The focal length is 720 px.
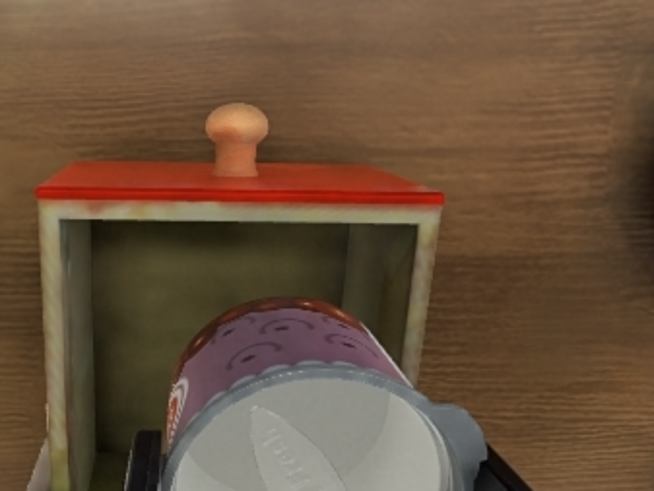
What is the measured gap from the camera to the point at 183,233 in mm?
285

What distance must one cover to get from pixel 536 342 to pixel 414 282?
14.1cm

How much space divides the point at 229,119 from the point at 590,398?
22.1 centimetres

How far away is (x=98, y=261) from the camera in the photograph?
0.280 m

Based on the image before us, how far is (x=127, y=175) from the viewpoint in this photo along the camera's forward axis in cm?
23.1

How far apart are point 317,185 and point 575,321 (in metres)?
0.170

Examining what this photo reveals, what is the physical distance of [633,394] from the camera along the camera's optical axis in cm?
35.8

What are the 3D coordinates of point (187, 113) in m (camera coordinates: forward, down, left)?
(0.291, -0.052, 0.057)

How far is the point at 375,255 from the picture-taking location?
10.27 inches

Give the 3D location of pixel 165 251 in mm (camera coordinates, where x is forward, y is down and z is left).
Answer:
(285, 2, 65)

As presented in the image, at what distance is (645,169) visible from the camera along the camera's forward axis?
0.336 metres

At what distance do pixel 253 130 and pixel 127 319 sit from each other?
101 millimetres

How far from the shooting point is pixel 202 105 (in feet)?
0.959

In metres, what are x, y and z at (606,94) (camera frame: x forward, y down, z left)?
(0.325, -0.057, -0.105)

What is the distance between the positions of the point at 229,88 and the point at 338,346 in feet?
0.541

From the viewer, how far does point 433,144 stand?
31.5 cm

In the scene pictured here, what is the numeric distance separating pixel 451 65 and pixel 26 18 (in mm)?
165

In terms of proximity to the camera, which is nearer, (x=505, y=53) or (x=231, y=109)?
(x=231, y=109)

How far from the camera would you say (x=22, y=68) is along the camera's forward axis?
10.81 inches
